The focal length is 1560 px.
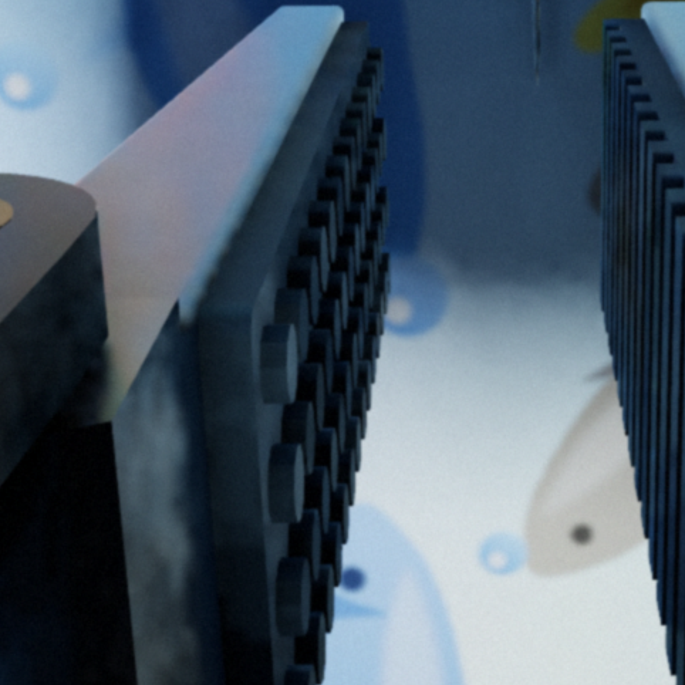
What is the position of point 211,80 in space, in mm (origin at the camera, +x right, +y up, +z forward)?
(-8, 15, 91)

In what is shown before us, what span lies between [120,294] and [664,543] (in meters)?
0.03

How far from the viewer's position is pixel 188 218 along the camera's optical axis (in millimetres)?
66

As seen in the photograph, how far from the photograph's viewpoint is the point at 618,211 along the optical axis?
100 mm

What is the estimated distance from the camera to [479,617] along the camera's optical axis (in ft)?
0.67

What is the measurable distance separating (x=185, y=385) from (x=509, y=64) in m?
0.13

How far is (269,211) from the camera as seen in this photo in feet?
0.23

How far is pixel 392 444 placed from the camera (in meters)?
0.20

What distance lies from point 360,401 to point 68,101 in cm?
10.2

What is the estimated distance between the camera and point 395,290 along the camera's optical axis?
7.43 inches

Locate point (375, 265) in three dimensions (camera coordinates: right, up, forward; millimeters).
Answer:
(2, 5, 104)

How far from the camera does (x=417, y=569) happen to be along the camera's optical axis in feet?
0.67

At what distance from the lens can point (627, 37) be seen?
0.10m

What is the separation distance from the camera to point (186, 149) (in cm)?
7.7

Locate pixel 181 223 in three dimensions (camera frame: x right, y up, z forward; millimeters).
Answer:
(-7, 5, 66)

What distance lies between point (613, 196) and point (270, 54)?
25 mm
